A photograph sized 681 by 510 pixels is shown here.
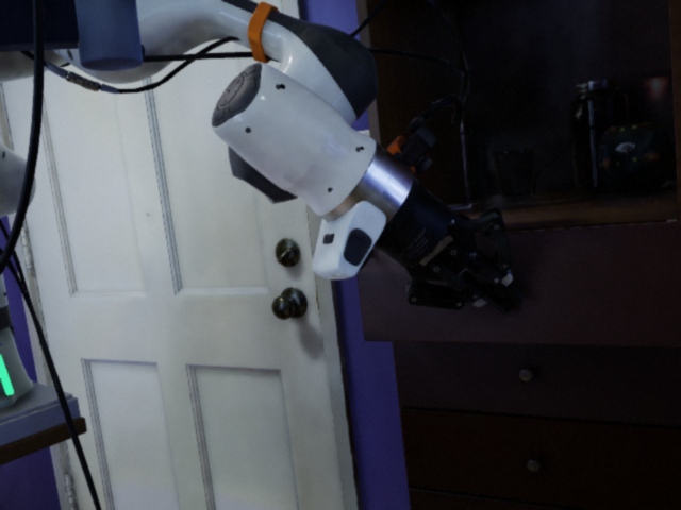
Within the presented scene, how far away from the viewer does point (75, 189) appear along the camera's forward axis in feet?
5.595

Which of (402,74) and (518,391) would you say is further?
(402,74)

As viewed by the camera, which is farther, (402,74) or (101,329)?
(101,329)

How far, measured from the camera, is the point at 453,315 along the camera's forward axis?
0.726m

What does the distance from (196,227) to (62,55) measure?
858 millimetres

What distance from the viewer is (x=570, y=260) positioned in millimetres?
658

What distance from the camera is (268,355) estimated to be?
1.488 m

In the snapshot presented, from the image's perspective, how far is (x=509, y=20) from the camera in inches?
43.77

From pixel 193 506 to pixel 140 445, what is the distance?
222mm

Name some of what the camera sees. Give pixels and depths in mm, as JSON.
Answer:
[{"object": "drinking glass", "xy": [515, 171], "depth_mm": 1061}, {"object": "rounded container", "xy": [648, 160], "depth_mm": 889}]

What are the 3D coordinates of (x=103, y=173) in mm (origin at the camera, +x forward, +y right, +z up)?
(1648, -605, 208)

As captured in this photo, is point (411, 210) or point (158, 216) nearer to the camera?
point (411, 210)

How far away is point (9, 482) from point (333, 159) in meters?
1.981

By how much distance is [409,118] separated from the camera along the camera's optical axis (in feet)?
3.047

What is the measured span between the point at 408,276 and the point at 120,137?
110.3cm

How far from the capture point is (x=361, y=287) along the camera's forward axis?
77.4 centimetres

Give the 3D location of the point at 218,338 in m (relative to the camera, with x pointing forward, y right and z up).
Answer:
(1.548, -0.292, -0.200)

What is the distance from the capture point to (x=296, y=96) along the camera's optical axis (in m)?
0.544
